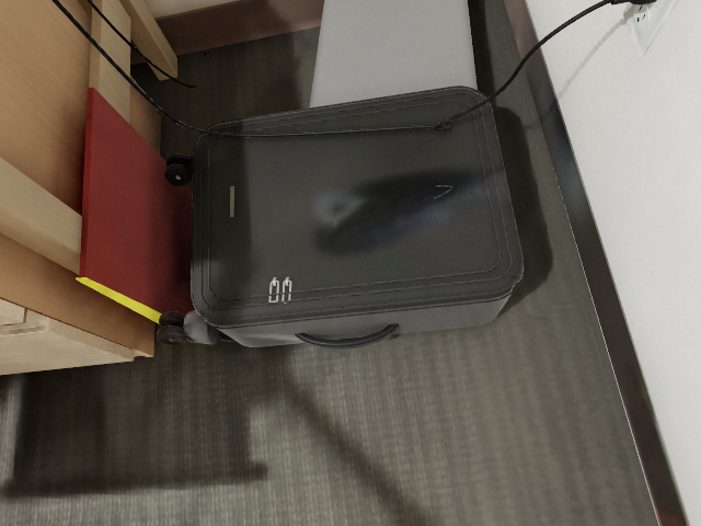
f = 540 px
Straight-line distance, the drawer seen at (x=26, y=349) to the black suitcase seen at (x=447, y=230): 66.1 centimeters.
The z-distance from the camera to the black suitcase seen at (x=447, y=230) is 82.2 centimeters.
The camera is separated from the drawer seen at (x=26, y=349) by 79.9 centimeters.
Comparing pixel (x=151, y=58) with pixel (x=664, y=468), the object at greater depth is pixel (x=151, y=58).
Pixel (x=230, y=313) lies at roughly 81.6 centimeters from the camera.
